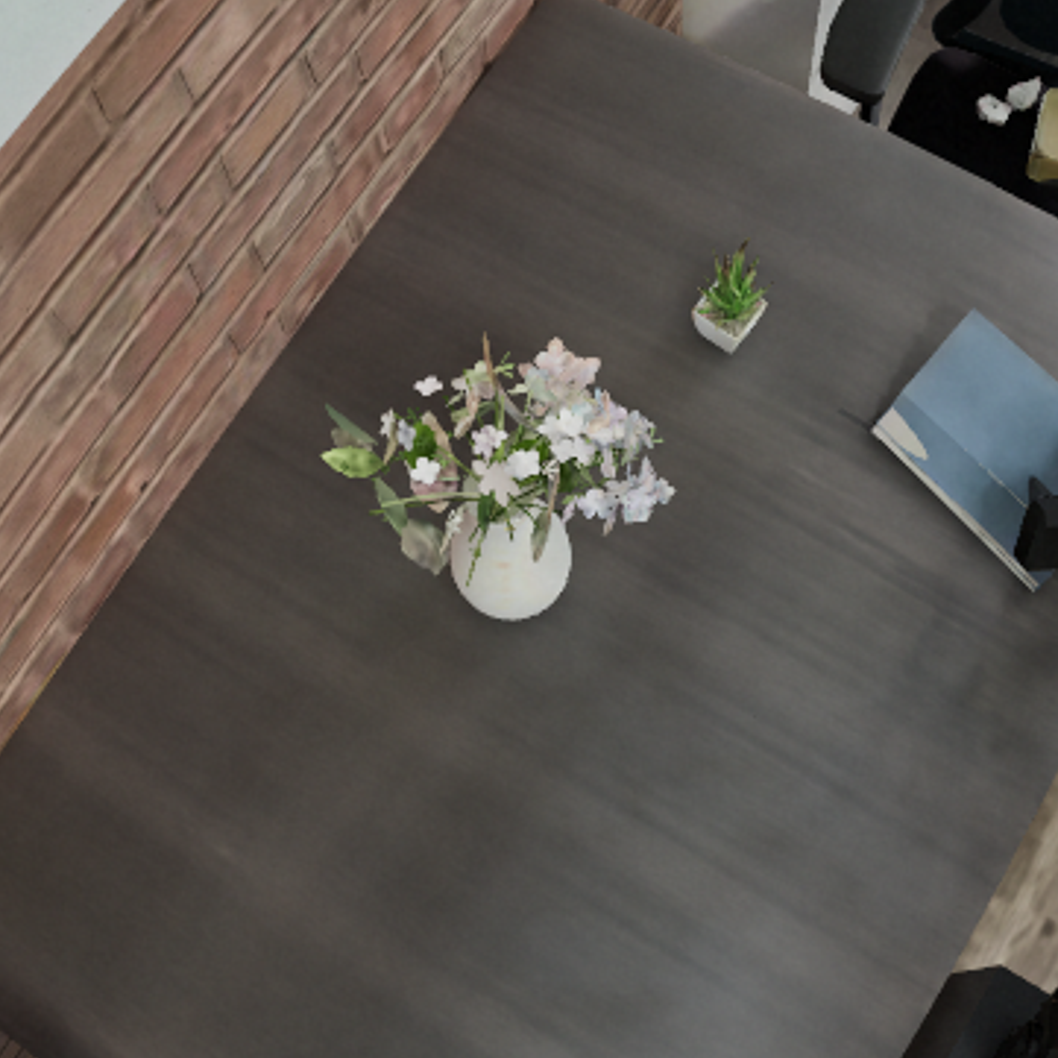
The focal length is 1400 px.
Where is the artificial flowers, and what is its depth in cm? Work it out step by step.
Location: (353, 452)
Edges: (369, 514), (618, 404)
Size in the image = sqrt((618 - 369)**2 + (514 - 404)**2) = 272 px
Physical size ~ 20.3 cm
Distance from the camera = focal length * physical size / size in the image = 1400 * 20.3 / 272 = 104.5 cm
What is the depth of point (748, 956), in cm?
110.7
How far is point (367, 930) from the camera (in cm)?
117.5
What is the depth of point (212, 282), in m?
1.198
